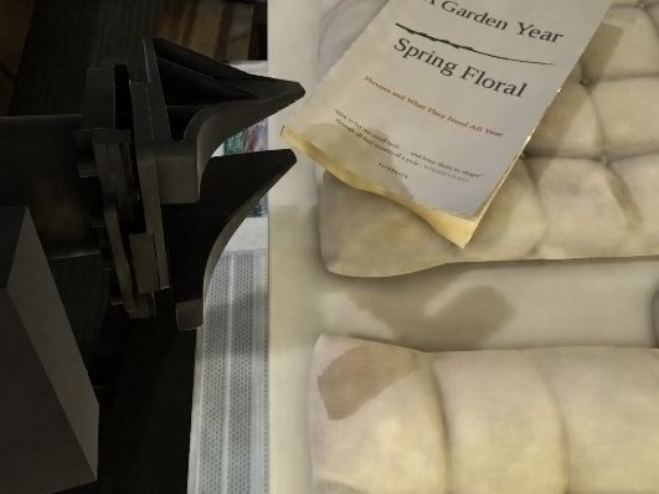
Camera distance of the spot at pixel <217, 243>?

193 millimetres

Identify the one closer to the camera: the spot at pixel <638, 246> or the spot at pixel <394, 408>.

the spot at pixel <394, 408>

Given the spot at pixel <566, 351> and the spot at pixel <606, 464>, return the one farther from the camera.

the spot at pixel <566, 351>

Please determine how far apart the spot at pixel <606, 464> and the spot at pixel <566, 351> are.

64 millimetres

